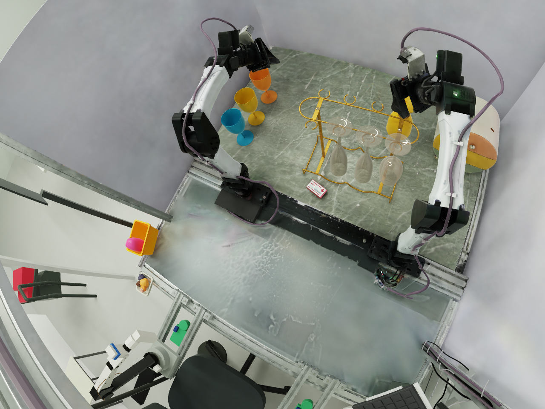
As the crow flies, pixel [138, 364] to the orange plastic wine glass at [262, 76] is 1243 mm.
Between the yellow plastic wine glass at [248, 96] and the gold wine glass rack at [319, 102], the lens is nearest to the gold wine glass rack.
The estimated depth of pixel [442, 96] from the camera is 419 mm.
